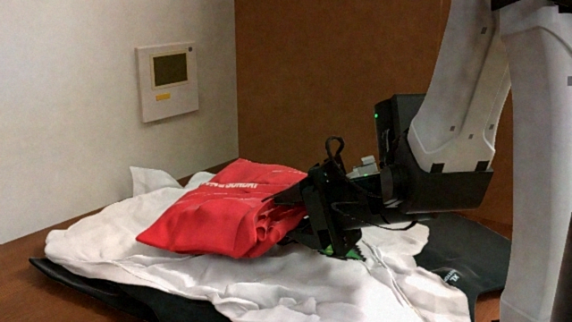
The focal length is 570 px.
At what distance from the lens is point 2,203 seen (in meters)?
0.819

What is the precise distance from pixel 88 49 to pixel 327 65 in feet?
1.336

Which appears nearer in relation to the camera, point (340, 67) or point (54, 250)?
point (54, 250)

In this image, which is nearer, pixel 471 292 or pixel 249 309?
pixel 249 309

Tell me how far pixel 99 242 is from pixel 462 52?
53.3 cm

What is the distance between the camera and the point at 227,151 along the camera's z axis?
120.1 centimetres

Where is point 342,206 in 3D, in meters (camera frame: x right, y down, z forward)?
(0.060, 0.048, 0.605)

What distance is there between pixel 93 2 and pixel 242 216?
460 mm

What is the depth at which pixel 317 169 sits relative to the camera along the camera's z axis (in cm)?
60.6

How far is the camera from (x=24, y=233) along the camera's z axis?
0.856m

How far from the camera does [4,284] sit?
719mm

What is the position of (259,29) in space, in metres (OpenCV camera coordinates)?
(-0.051, -0.256, 1.108)

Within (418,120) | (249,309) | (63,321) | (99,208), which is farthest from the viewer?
(99,208)

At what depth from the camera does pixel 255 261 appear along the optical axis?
686mm

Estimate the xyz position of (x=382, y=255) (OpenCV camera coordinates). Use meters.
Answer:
(0.118, 0.115, 0.693)

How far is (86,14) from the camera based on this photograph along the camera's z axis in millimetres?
874

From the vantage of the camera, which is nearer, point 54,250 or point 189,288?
point 189,288

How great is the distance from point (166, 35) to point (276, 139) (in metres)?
0.297

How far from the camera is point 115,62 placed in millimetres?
934

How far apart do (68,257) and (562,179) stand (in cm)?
61.0

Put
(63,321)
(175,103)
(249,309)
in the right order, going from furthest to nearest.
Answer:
1. (175,103)
2. (63,321)
3. (249,309)

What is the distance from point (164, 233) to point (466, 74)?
417mm

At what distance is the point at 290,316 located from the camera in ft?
1.797
